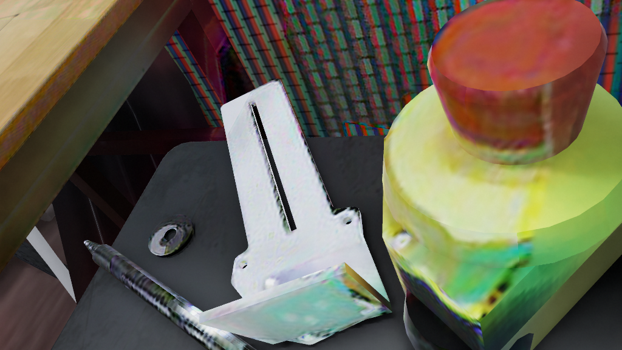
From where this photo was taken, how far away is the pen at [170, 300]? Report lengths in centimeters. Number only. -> 20.9
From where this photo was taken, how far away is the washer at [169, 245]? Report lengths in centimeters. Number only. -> 24.4
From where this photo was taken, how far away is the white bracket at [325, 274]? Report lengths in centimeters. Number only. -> 16.2
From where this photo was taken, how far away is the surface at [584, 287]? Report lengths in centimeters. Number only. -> 16.3
